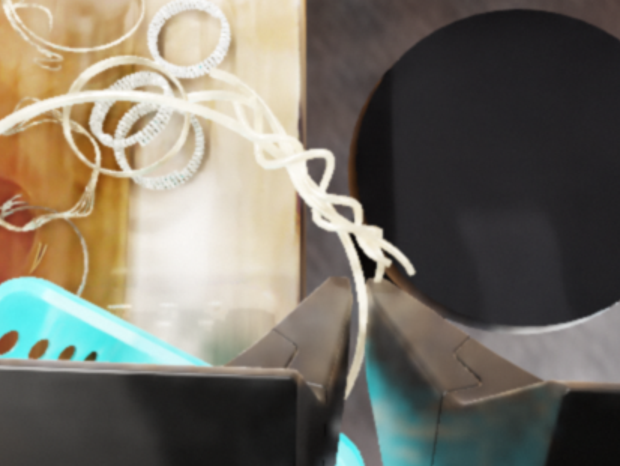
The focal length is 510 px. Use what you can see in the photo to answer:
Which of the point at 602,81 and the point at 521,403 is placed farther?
the point at 602,81

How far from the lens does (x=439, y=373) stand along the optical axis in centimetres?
6.3

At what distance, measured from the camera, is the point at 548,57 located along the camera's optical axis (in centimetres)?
60.9

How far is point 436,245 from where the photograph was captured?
0.59 meters

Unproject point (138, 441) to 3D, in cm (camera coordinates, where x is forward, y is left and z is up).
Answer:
(3.8, 1.3, -1.6)

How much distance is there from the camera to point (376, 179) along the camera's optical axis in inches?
23.87

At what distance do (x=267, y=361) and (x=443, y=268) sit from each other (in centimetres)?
54.3

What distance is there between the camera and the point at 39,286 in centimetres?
25.6

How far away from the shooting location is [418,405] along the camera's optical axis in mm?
68

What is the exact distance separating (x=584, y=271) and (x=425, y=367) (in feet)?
1.92

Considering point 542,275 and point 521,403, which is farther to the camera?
point 542,275

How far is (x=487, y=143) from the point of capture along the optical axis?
595 mm

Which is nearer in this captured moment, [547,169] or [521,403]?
[521,403]

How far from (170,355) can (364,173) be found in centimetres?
40.8

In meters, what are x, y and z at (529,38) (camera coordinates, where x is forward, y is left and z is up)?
(0.615, -0.262, 0.232)

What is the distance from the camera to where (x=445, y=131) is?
1.981ft

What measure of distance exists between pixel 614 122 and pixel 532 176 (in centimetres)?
11.6
